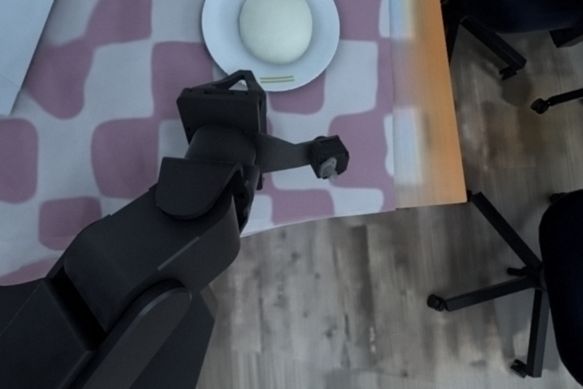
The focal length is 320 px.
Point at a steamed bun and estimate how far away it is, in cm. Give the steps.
Location: (265, 22)
Edges: (240, 23), (312, 23)
Span in pixels = 312 − 240 = 72 px
Real span ≈ 8.0 cm
Depth = focal length × real span ÷ span in pixels = 320 × 8.0 ÷ 72 = 35.6 cm
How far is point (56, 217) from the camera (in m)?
0.35
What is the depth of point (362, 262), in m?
1.15
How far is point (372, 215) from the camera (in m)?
1.16
